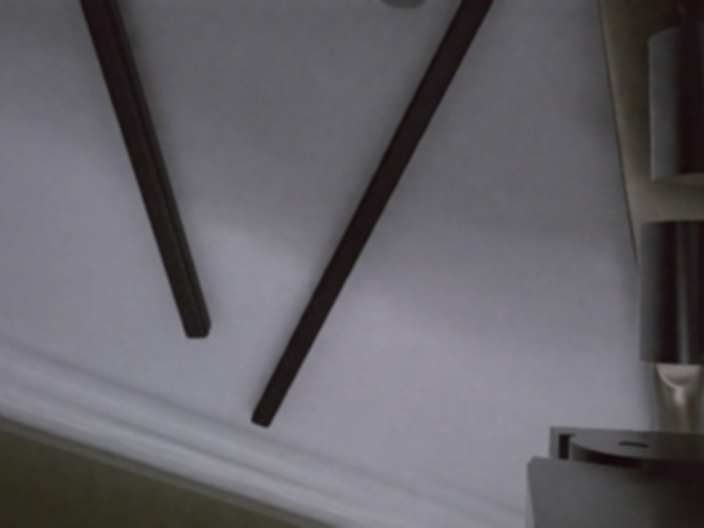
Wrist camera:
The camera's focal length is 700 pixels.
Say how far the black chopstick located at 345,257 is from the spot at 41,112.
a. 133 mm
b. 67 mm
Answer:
b.
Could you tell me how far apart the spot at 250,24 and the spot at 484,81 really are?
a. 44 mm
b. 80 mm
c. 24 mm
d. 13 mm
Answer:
a.
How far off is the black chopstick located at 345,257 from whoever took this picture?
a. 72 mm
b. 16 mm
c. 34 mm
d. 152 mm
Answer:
d.
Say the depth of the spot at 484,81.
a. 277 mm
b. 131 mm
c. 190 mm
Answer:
b.
